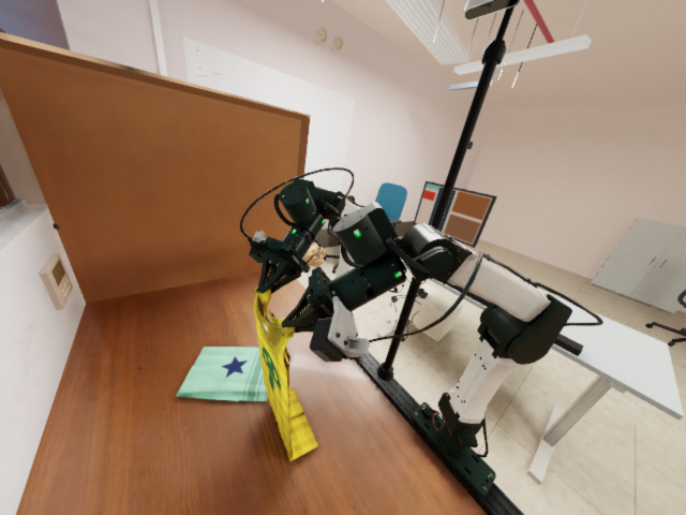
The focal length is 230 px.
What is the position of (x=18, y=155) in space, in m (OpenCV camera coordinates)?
(-0.906, -0.286, 0.631)

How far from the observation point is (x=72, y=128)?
0.66 meters

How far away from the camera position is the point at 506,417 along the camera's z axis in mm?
1494

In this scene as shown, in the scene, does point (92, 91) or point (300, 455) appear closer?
point (300, 455)

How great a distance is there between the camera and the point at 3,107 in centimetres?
58.8

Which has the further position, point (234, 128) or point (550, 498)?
point (550, 498)

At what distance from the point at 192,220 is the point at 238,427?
77.6cm

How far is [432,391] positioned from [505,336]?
1482 millimetres

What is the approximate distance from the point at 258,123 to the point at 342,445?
1.11 meters

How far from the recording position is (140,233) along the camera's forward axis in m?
0.86

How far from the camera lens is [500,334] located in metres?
0.40

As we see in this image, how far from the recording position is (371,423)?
2.040 feet

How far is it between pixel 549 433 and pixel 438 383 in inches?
24.43

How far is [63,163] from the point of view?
67.8 centimetres

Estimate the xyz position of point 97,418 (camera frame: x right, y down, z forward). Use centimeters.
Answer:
(-58.4, 38.3, 53.6)

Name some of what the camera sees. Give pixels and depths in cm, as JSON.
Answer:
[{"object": "tea towel", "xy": [227, 381], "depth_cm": 64.7}]

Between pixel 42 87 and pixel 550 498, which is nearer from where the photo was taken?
pixel 42 87

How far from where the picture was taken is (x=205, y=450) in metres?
0.52
